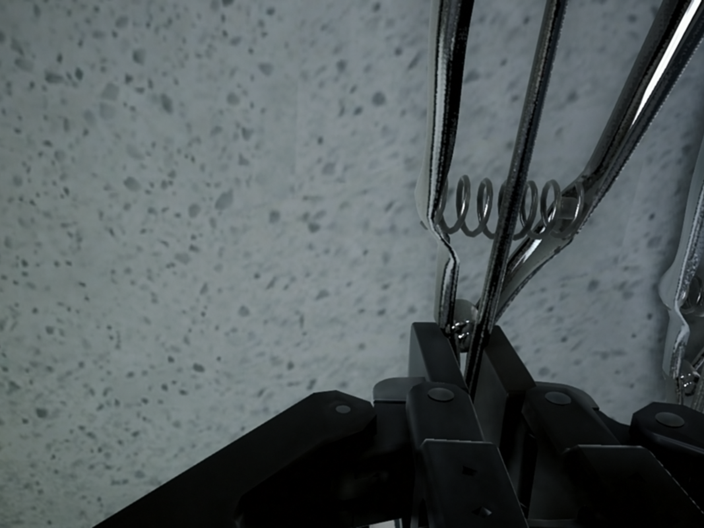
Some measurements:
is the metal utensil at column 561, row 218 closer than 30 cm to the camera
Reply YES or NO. YES.
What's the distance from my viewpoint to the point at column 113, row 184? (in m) Maybe 0.210 m.
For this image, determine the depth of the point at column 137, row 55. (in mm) I'd estimate 194 mm.
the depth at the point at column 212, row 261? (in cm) About 22.3 cm from the camera.
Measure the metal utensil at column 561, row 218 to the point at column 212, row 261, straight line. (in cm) Best guess: 11.9 cm.
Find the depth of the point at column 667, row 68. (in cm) Maybe 12.7 cm.
